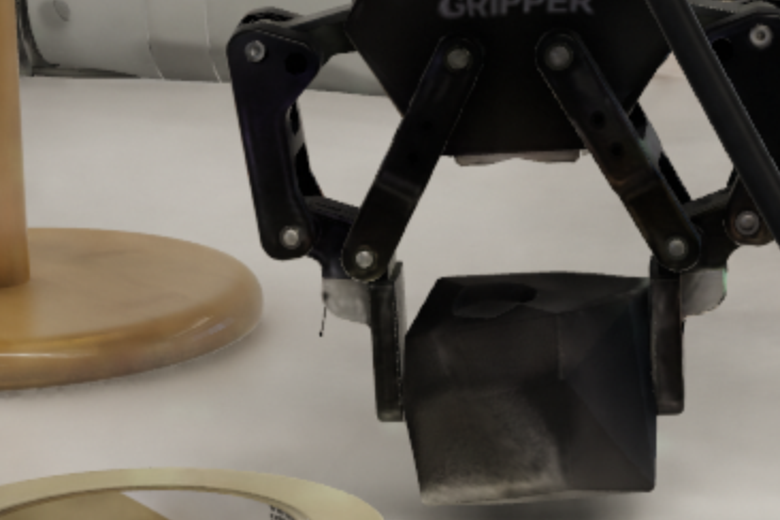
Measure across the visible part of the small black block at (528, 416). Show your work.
Real size ≈ 6.0 cm
Edge pixels: (522, 273), (533, 500)
Size in pixels = sqrt((533 - 522)^2 + (500 - 273)^2) = 227 px
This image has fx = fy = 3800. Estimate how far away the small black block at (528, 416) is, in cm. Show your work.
Depth = focal length * real size / size in pixels = 3800 * 6.0 / 227 = 100.4 cm
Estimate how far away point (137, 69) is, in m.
1.567
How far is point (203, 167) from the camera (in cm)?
139.8
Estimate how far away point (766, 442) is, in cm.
103.4
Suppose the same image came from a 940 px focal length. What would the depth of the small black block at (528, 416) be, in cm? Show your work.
Depth = focal length * real size / size in pixels = 940 * 6.0 / 227 = 24.8 cm
